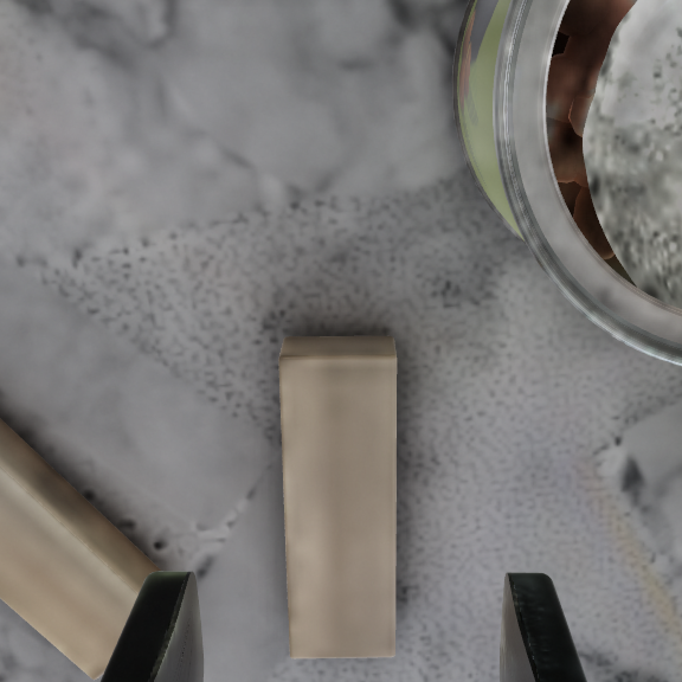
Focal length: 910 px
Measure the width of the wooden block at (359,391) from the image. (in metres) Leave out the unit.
0.025
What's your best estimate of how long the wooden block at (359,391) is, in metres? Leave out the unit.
0.077
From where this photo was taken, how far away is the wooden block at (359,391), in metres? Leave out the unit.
0.194
